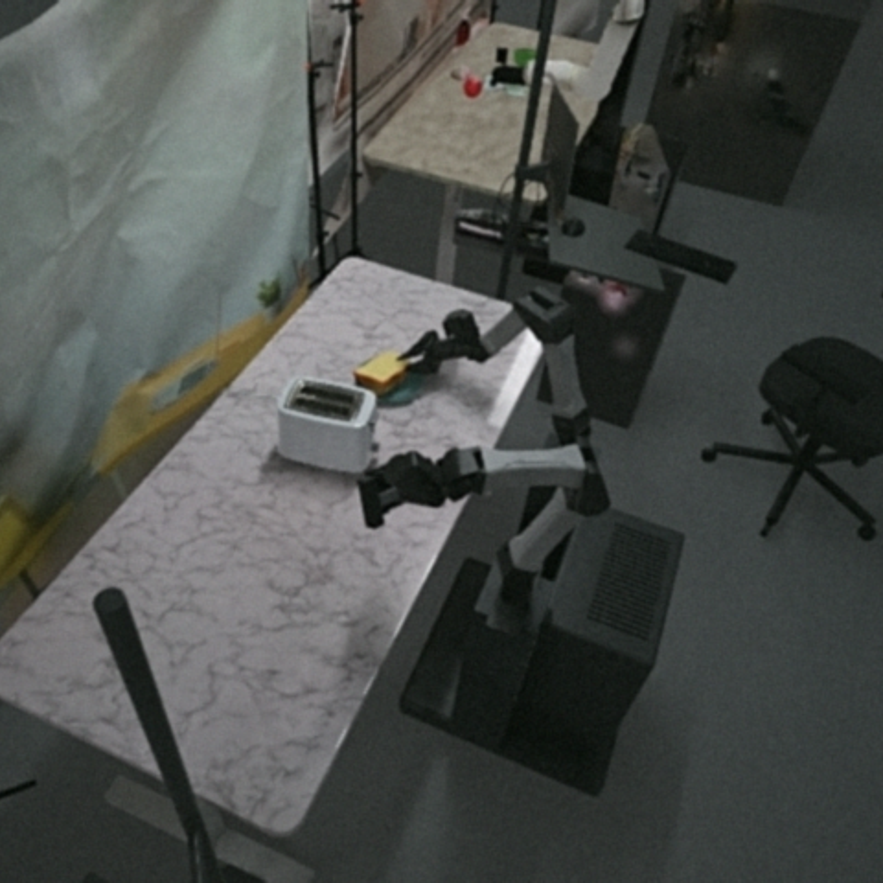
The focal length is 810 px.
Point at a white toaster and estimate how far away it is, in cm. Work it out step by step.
Pixel: (309, 422)
Edge pixels: (277, 416), (376, 432)
Size in the image = sqrt((376 - 277)**2 + (432 - 416)**2) = 100 px
True size ~ 24.5 cm
Depth = focal length * true size / size in the image = 810 * 24.5 / 100 = 198.4 cm
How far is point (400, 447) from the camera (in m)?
2.032
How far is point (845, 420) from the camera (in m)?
2.591
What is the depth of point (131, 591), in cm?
170.2
